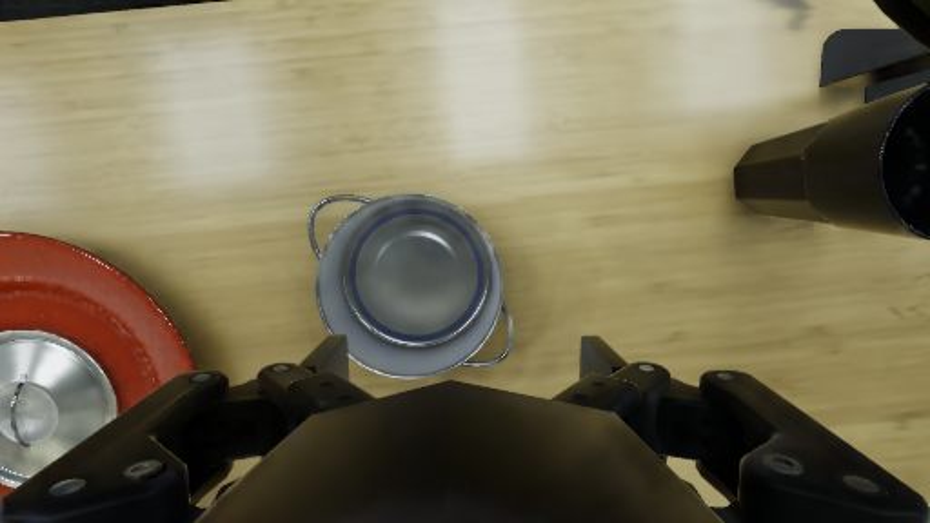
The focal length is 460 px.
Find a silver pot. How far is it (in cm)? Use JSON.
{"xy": [413, 311], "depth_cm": 34.0}
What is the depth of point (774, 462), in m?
0.078
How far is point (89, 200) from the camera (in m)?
0.326
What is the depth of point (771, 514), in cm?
7.3
